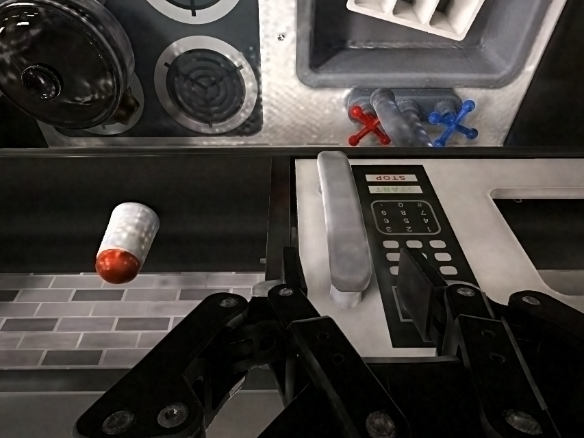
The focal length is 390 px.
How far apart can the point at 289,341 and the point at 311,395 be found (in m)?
0.018

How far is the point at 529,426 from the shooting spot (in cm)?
6.9

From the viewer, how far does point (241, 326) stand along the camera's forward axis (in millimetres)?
112

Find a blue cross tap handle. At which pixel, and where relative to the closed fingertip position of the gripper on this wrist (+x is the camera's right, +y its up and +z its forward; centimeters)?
[433,117], offset (12.5, 12.7, 24.2)

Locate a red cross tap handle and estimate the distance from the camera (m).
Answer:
[365, 120], 0.414 m

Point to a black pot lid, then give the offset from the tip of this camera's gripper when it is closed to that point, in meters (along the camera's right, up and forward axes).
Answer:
[22, 48], offset (-0.260, 0.170, 0.166)

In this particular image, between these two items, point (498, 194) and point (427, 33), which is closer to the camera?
point (498, 194)

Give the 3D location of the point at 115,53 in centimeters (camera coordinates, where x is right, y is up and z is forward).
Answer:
(-16.6, 15.5, 36.4)

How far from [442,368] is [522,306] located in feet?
0.133

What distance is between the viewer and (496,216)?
226 mm

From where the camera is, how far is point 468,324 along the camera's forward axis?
99mm

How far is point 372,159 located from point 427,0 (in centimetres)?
26.2

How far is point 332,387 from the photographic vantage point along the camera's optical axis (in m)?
0.077

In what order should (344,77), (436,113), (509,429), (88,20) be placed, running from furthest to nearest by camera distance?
(344,77) > (436,113) > (88,20) > (509,429)

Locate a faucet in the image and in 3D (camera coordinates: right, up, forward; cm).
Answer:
(404,129), at (9.0, 7.1, 31.3)

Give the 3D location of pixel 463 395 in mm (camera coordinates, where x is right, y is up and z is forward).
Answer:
(36, -37, 82)

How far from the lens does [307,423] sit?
7.5 centimetres

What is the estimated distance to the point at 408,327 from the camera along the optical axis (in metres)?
0.171

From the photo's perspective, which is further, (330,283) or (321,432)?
(330,283)

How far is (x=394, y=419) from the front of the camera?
0.227ft

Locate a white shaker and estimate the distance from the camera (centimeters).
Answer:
(132, 235), 26.8 centimeters

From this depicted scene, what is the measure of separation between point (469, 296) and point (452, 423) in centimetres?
5.3
